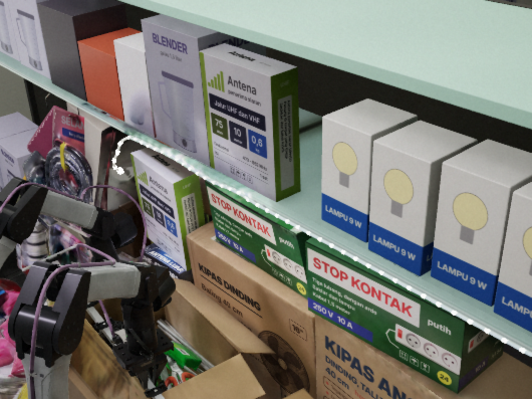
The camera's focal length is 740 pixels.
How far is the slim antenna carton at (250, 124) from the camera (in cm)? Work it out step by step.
Actual size ≈ 26.1 cm
Opposite edges: (248, 51), (252, 189)
Size in the image = √((252 − 248)² + (189 − 51)²) = 138 px
Distance = focal length × actual size ÷ size in the image = 740 × 26.1 ÷ 138 = 140.0 cm
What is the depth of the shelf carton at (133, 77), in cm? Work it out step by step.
Actual size ≈ 21.3 cm
Opposite edges: (128, 36), (141, 130)
Size in the image = √((141 − 128)² + (130 − 36)²) = 95 px
Distance = focal length × actual size ÷ size in the image = 740 × 21.3 ÷ 95 = 165.9 cm
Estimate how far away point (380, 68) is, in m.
1.022
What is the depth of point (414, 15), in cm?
121.9
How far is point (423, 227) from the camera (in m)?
1.108
